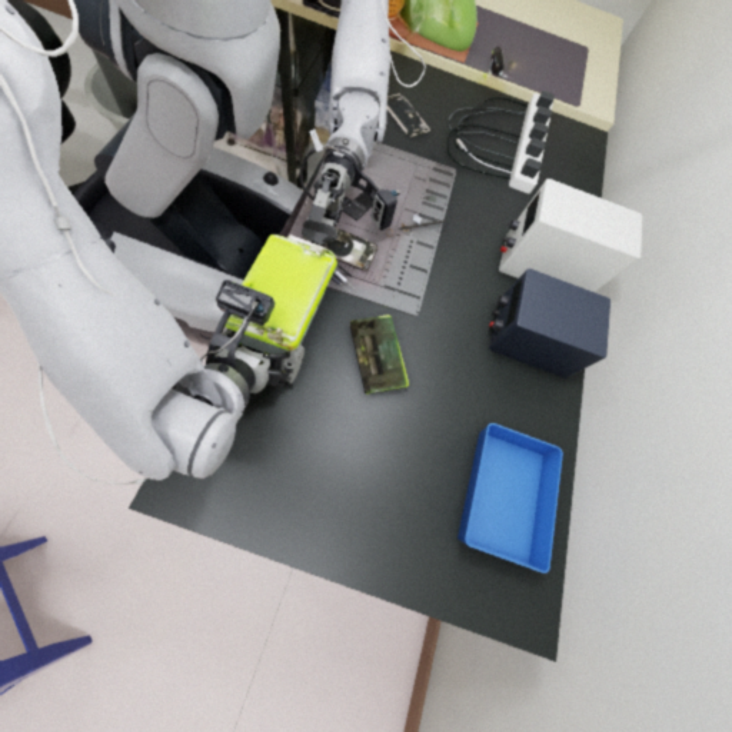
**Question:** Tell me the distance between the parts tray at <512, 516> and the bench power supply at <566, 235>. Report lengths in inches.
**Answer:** around 19.2 inches

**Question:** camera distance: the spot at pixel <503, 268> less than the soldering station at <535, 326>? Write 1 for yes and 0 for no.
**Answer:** 0

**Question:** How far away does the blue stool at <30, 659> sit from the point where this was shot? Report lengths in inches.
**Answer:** around 32.4 inches

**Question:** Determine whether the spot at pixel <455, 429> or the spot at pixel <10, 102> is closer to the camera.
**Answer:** the spot at pixel <10, 102>

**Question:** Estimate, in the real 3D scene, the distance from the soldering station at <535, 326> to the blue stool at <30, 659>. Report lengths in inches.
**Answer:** around 49.6 inches

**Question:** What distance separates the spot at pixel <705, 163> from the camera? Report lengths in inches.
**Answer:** around 27.4 inches

